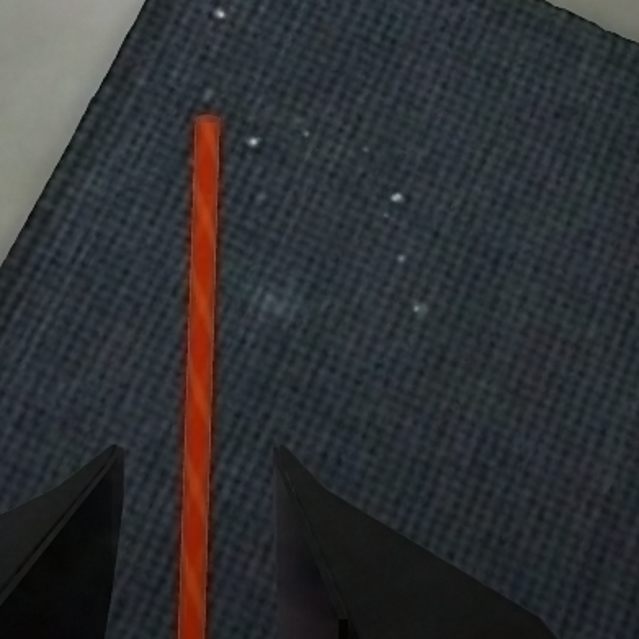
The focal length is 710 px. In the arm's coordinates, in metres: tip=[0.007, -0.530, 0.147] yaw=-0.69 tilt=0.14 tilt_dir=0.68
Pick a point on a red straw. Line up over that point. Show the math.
Red straw: at (206, 198)
Spot straight below the gripper: (203, 433)
Error right in the picture ≈ 0.000 m
Error up in the picture ≈ 0.074 m
Picture right, in the arm's axes = (cos(yaw), sin(yaw)) = (cos(-0.69), sin(-0.69)) = (0.771, -0.637)
Picture up, in the arm's axes = (-sin(yaw), cos(yaw)) = (0.637, 0.771)
Move = error right * picture right + error up * picture up = 0.000 * (0.771, -0.637) + 0.074 * (0.637, 0.771) = (0.047, 0.057) m
New position = tip + move = (0.007, -0.530) + (0.047, 0.057) = (0.054, -0.473) m
Length of the move = sqrt(0.047^2 + 0.057^2) = 0.074 m
Already lined up (within 0.02 m)? 0.074 >= 0.02, so no
